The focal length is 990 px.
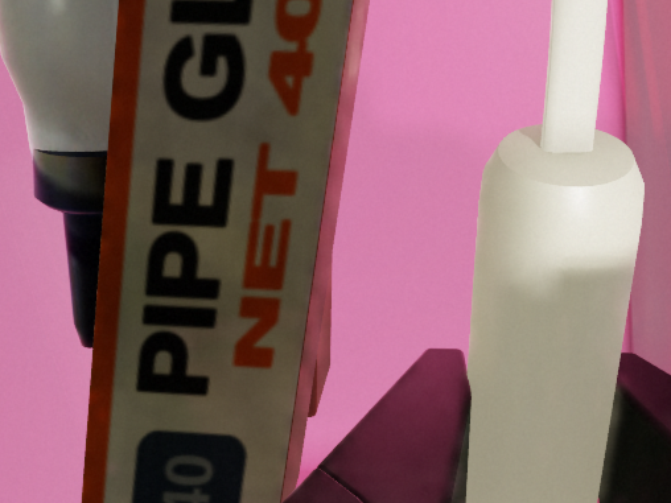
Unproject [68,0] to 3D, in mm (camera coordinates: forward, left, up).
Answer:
(125, 33, 31)

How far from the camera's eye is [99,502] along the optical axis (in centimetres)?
14.1

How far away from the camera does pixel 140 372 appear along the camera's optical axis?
0.439ft

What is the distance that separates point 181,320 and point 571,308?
0.201ft

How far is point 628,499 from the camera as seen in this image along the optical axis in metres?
0.093

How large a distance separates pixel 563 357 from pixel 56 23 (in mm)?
78

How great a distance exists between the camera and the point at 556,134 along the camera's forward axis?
82mm

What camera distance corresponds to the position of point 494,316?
8.8 cm

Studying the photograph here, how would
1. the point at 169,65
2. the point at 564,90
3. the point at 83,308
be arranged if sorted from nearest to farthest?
the point at 564,90 → the point at 169,65 → the point at 83,308

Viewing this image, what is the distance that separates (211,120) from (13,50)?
0.097 ft

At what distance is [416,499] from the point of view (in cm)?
7.1

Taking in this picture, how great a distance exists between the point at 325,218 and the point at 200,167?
0.69 inches

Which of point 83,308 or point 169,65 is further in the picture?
point 83,308

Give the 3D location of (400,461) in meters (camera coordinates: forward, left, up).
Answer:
(0.078, -0.005, -0.016)

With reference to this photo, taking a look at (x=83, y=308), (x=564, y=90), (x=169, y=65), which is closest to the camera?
(x=564, y=90)

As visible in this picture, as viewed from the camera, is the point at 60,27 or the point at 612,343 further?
the point at 60,27

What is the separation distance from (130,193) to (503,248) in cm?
5.8

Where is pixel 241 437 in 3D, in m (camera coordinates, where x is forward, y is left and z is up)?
(0.135, 0.013, -0.025)

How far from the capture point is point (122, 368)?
0.439 feet

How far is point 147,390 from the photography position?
134mm

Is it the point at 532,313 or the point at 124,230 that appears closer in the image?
the point at 532,313

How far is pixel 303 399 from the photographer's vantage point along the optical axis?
0.145 m

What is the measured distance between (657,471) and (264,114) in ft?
0.203
